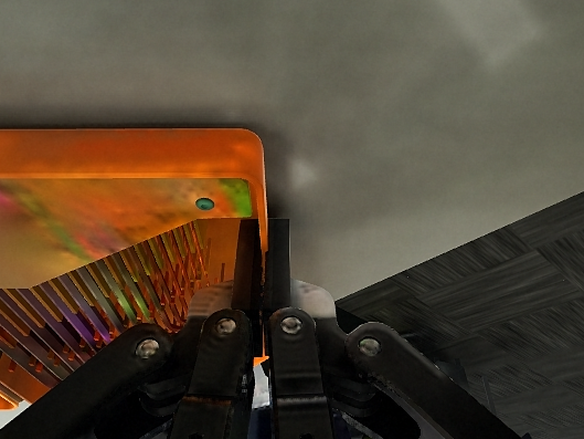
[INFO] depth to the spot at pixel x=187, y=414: 9.6 cm
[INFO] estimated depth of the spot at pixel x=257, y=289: 13.0 cm
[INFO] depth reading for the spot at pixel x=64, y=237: 13.5 cm
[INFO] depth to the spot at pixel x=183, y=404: 9.8 cm
